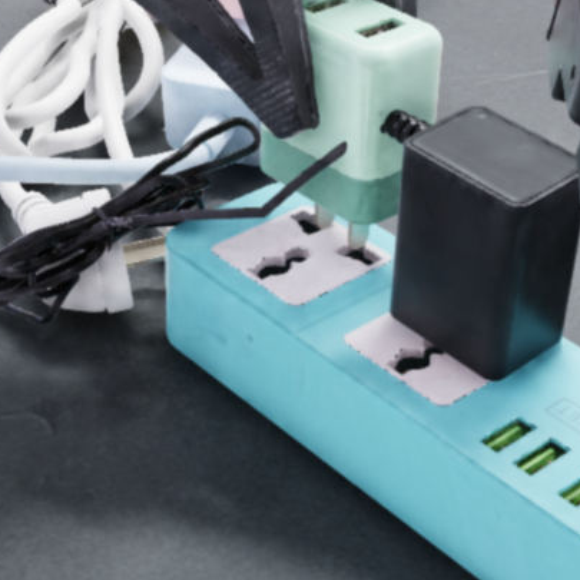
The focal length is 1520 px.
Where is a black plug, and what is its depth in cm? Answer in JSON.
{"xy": [519, 211], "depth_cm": 31.4}
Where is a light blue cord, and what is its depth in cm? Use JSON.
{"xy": [89, 172], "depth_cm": 42.0}
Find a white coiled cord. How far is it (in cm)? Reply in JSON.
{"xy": [112, 131], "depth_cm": 46.7}
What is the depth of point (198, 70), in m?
0.474
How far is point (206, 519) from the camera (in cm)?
35.2
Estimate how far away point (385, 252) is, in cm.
38.6
